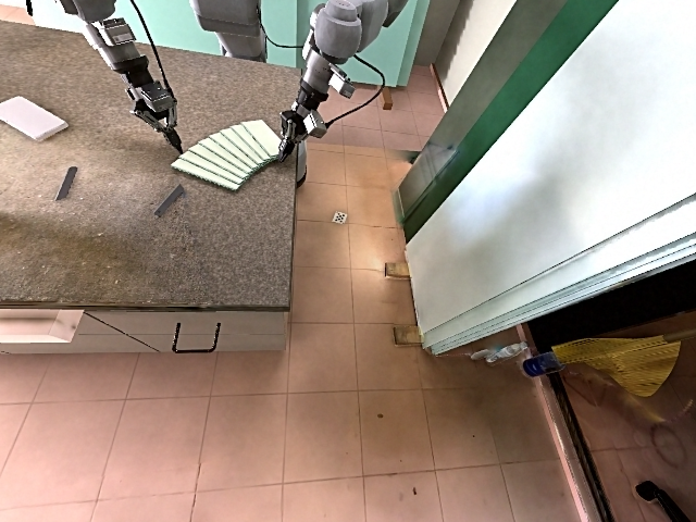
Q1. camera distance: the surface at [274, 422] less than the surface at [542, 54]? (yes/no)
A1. no

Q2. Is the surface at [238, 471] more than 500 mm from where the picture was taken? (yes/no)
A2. yes

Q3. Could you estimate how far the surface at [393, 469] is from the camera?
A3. 1078 mm or so.

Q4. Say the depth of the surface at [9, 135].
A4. Roughly 636 mm from the viewpoint.

